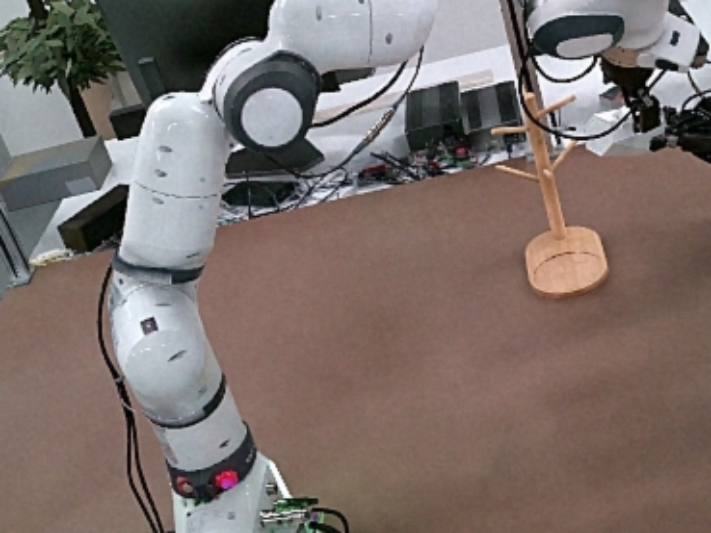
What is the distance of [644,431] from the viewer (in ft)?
5.468

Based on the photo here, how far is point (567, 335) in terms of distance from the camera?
1.911 meters

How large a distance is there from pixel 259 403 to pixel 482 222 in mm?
593

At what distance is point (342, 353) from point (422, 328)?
0.469 feet

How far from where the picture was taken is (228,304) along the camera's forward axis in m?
2.305

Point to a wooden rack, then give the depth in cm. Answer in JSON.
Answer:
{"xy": [563, 276], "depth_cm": 204.3}

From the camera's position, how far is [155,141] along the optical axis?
1.413m

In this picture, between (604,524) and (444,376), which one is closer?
(604,524)

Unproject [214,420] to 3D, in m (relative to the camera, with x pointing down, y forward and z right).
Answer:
(0.196, 1.565, -0.179)

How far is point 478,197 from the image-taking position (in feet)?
7.868

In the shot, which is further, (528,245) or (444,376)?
(528,245)

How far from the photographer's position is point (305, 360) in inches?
81.24

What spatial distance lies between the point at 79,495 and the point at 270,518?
45.1cm

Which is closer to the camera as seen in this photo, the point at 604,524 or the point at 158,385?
the point at 158,385

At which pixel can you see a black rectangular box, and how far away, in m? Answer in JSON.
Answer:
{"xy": [103, 220], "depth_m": 2.725}

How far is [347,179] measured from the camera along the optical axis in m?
2.625

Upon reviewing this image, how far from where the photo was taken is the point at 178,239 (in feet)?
4.745

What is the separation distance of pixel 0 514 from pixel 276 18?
976 millimetres

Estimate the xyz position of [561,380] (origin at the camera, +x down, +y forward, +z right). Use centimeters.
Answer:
(17.1, 181.8, 31.0)
